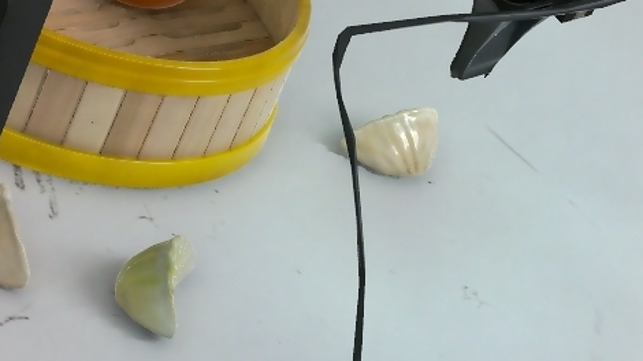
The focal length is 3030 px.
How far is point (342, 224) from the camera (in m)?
1.41
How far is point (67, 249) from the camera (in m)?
1.30
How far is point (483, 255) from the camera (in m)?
1.44
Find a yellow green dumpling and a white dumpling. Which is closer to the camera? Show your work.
Yellow green dumpling: at (149, 296), depth: about 127.0 cm
White dumpling: at (385, 144), depth: about 145.5 cm
Compare the depths: 127.0 < 145.5
Closer to the camera: yellow green dumpling
